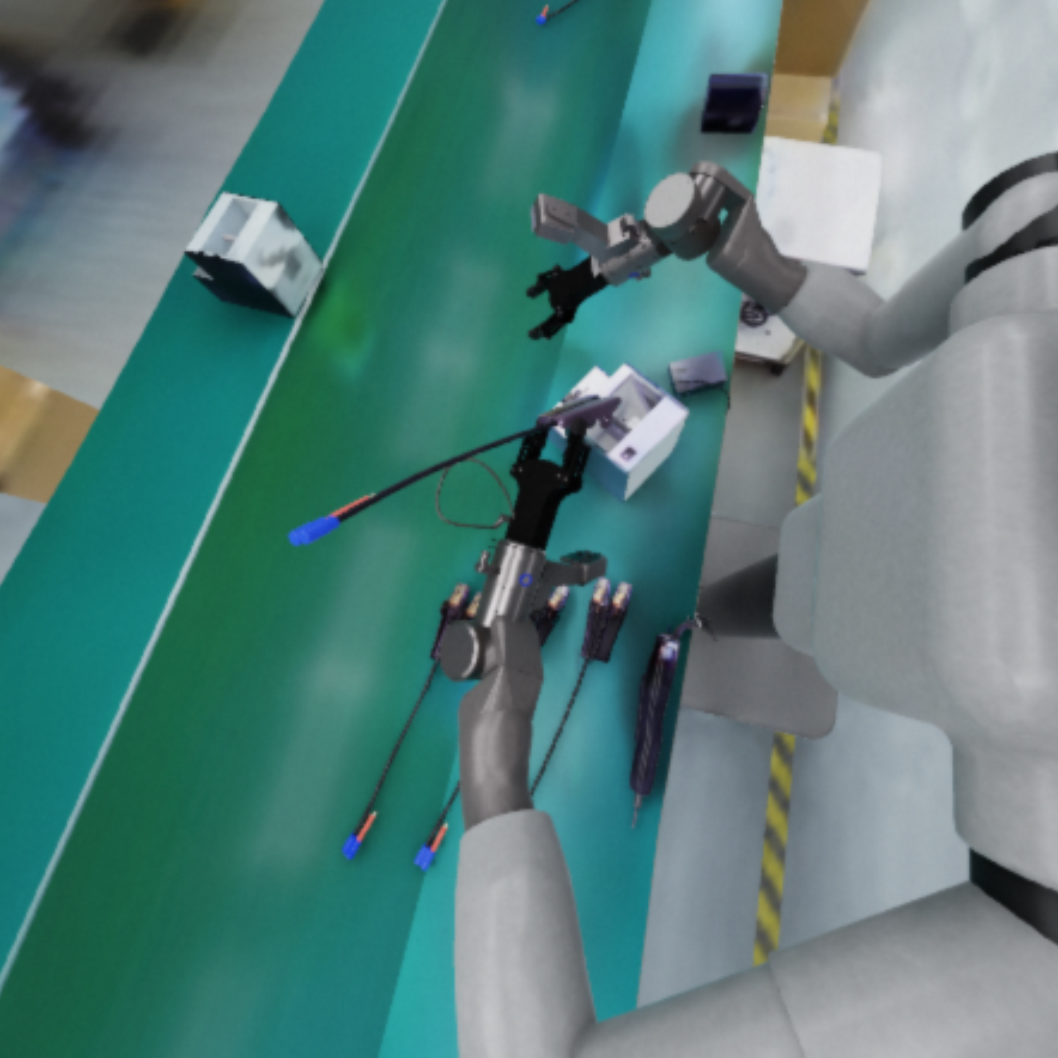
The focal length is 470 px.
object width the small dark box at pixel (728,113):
114 millimetres.
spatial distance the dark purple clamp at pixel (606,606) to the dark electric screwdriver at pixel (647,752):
193 millimetres.
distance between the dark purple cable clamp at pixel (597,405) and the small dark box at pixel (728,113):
816 millimetres.
